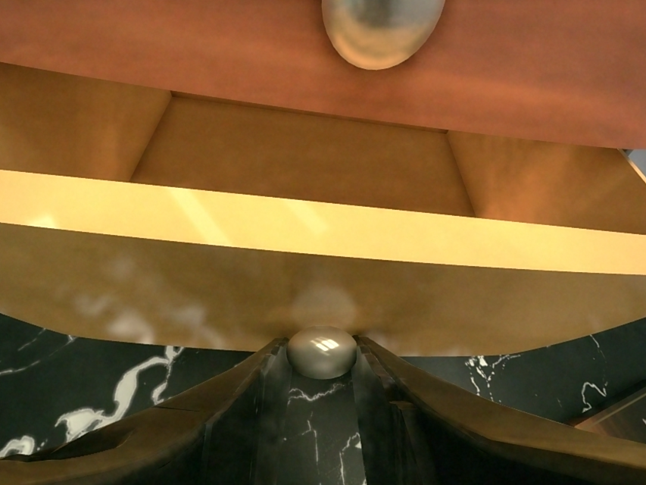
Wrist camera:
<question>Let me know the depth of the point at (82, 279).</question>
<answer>7.0 centimetres</answer>
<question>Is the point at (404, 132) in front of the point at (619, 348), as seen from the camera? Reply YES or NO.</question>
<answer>YES</answer>
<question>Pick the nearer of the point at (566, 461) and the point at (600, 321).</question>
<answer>the point at (566, 461)</answer>
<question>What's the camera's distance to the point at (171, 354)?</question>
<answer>20.8 centimetres</answer>
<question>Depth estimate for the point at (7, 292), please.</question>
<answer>8.0 centimetres</answer>
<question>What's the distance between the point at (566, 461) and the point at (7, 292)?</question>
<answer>11.9 centimetres</answer>
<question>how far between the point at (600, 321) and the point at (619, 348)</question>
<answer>26.4 centimetres</answer>
